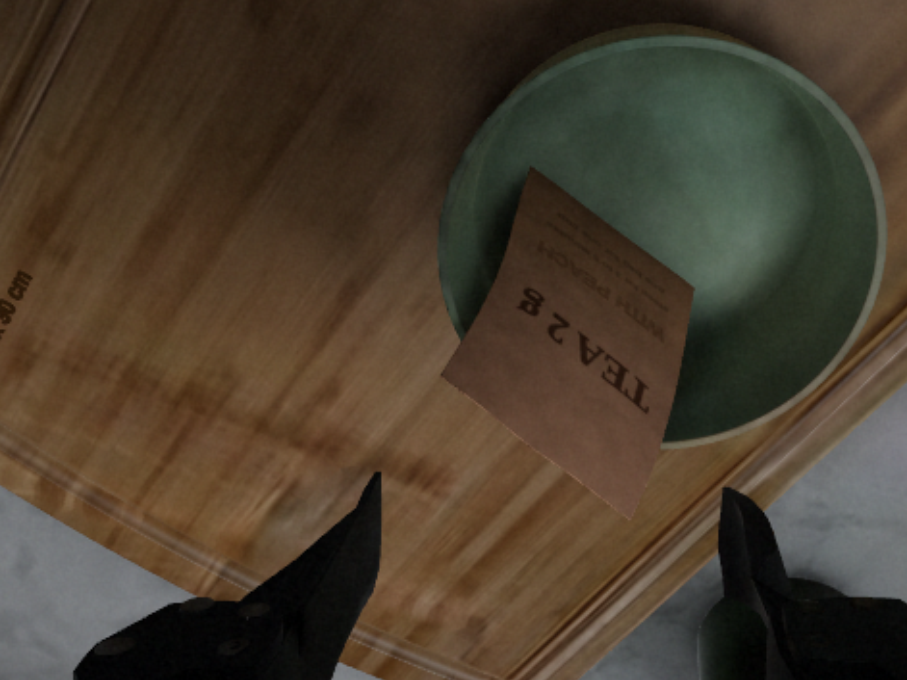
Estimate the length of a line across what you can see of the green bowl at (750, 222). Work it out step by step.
True size ≈ 11.1 cm
Edges: (481, 125), (860, 329)
Size in pixels = sqrt((860 - 481)^2 + (329 - 125)^2) = 430 px
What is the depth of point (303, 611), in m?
0.132
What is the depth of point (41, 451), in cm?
31.8
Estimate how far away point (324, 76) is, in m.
0.253
